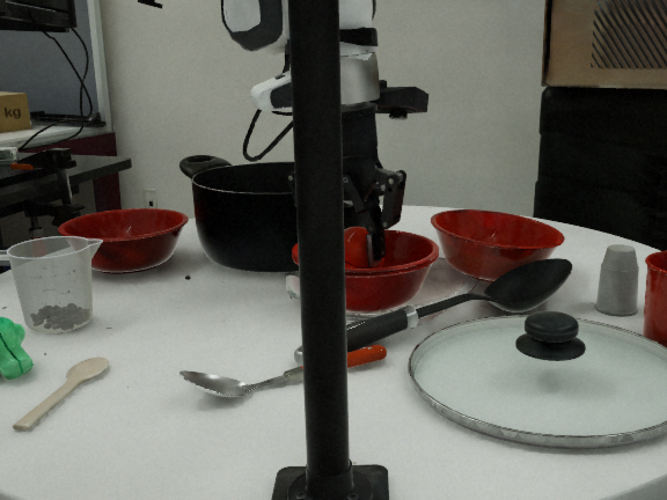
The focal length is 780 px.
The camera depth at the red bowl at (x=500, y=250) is eighty-seven centimetres.
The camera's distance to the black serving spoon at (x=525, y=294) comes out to eighty-seven centimetres.
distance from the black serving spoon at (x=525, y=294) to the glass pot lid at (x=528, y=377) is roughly twenty-five centimetres
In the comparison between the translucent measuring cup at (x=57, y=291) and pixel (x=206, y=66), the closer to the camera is the translucent measuring cup at (x=57, y=291).
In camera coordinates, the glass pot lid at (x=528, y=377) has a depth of sixty-three centimetres.
